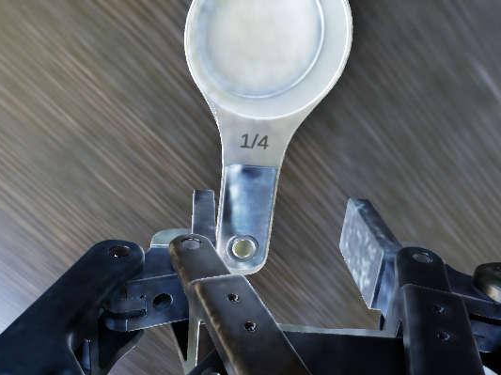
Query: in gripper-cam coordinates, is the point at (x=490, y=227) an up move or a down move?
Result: Down.
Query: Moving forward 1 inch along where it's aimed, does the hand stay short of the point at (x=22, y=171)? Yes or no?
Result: Yes.
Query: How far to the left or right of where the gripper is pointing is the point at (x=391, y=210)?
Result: 2.5 inches to the right.
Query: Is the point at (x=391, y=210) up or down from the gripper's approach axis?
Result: Down.
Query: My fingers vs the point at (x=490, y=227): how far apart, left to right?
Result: 4.5 inches to the right.
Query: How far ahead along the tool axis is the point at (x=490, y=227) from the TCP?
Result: 1.9 inches.
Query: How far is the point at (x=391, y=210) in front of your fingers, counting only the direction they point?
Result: 1.9 inches.
